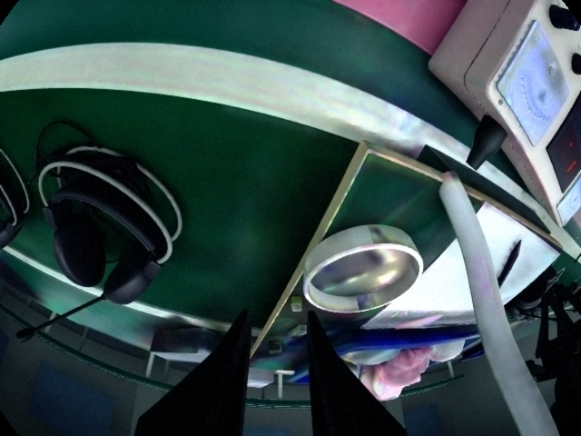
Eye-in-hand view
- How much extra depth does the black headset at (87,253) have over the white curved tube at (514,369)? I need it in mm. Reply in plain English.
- Around 157 mm deeper.
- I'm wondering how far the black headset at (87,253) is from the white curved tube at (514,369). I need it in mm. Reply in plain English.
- approx 391 mm
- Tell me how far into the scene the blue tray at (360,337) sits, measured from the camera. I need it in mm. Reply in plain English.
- About 269 mm from the camera.
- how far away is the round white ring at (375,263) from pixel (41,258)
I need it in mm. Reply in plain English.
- Straight line: 624 mm.
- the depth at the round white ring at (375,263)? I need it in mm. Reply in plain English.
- It's about 176 mm away.
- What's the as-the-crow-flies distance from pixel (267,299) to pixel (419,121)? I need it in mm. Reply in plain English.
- Just about 306 mm.
